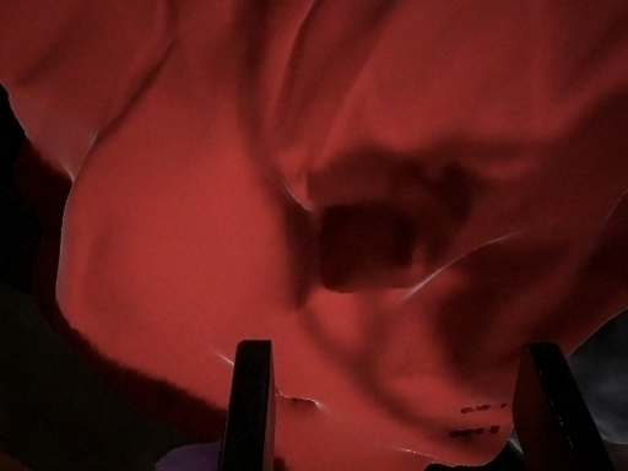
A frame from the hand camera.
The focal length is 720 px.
**Question:** What's the lateral misalignment of the surface at (66, 434) relative to the jaws? Use mm. Leave out the unit. Count right as positive.
**Answer:** -158

**Question:** Hey, is the surface at (451, 375) within 100 millimeters of your fingertips right now?
**Answer:** Yes

**Question:** Tell me the sideways offset of the surface at (75, 75) relative to the end effector. Use mm. Leave out the unit. Use signs: + is right.
**Answer:** -87

**Question:** What's the distance to the surface at (75, 75) from the camera position? Use mm. Leave out the unit.
**Answer:** 212

**Question:** What depth does the camera see the surface at (66, 434) at? Use mm. Leave out the unit.
**Answer:** 412

